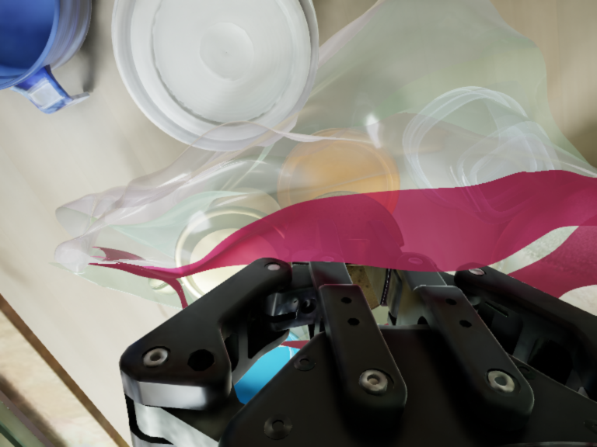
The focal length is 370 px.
what is distance of pixel (308, 63) to the camera
approximately 17.4 cm

Identify whichever of pixel (464, 311) and pixel (302, 293) lies farther from the camera.
pixel (302, 293)

How much farther than pixel (406, 334) is pixel (61, 124) from the camera?
approximately 15.5 cm

Could you check if pixel (360, 433) is closer to the camera than 15 cm? Return a boolean.
true

